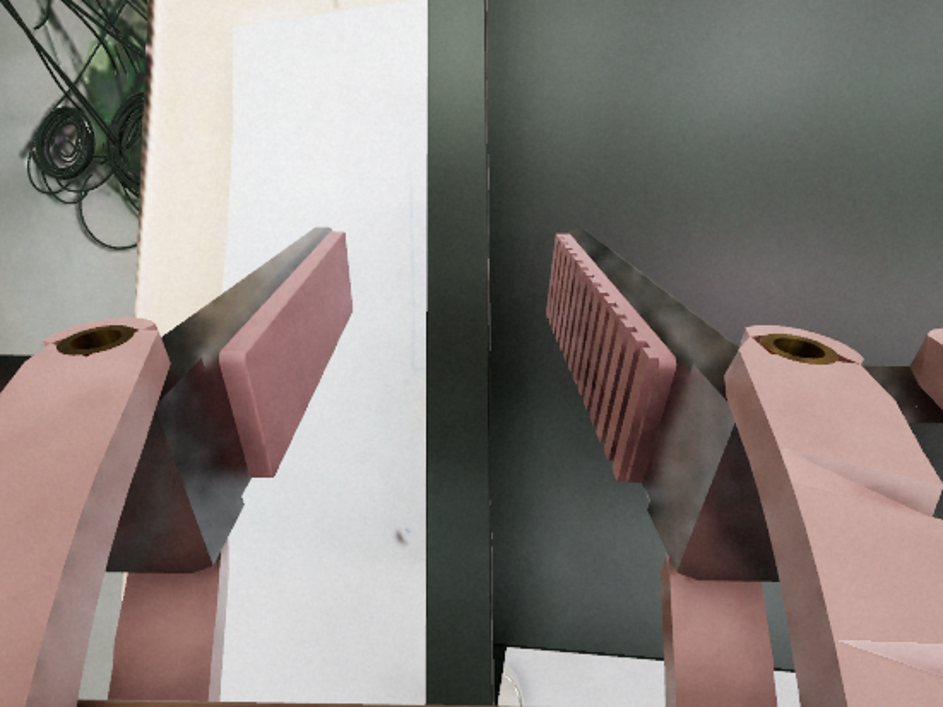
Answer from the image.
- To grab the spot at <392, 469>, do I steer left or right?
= left
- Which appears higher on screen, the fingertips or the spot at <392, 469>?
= The fingertips
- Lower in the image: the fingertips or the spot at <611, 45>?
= The fingertips
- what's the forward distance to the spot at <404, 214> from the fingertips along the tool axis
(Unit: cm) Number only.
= 20.4
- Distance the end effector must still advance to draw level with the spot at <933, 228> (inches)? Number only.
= 0.8
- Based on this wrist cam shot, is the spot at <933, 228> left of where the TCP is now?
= Nope
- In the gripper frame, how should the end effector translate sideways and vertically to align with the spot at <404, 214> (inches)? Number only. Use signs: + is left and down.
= (1.2, 1.2)
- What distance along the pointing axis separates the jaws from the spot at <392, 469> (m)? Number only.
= 0.112
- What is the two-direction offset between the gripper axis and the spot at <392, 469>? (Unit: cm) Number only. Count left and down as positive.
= (3.6, 16.7)
